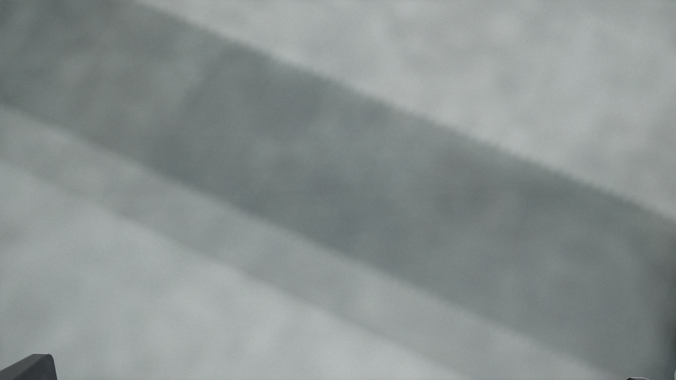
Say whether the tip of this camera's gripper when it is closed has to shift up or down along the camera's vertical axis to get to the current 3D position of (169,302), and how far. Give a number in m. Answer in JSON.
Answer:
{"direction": "down", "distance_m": 0.089}

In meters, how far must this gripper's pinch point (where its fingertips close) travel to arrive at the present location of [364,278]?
0.682

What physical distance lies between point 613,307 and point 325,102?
403mm

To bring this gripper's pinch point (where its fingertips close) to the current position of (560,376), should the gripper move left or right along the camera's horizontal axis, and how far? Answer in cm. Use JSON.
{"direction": "right", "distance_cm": 23.2}

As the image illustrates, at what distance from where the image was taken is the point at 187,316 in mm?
776

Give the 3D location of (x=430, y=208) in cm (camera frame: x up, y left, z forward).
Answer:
(-2.1, -10.6, 82.8)

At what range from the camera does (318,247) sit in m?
0.808

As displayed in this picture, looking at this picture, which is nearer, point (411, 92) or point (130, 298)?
point (130, 298)

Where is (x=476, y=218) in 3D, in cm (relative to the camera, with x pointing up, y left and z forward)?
(-3.2, -15.7, 82.4)

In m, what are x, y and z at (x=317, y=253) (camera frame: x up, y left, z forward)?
(-0.071, 0.023, 0.805)

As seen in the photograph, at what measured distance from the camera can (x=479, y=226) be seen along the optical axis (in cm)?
82.0

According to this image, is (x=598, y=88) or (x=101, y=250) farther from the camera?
(x=598, y=88)

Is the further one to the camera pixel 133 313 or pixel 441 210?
pixel 441 210

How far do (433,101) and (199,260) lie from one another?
0.338m

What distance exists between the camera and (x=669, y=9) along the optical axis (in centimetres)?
94.1

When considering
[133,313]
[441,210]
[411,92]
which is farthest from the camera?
[411,92]

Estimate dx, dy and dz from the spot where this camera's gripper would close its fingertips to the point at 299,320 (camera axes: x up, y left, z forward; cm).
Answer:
(-10.7, 4.1, 66.0)

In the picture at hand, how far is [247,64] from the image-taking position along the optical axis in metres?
0.901

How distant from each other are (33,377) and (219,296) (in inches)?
27.15

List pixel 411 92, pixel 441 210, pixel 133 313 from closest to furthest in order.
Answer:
pixel 133 313 < pixel 441 210 < pixel 411 92

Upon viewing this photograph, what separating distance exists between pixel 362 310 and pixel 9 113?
0.484m

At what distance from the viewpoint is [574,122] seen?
87.4 centimetres

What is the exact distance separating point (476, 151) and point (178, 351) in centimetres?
40.6

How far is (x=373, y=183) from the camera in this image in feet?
2.754

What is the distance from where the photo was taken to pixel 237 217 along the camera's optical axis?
2.693 ft

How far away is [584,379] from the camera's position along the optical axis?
75.4 cm

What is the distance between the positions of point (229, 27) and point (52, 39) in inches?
8.78
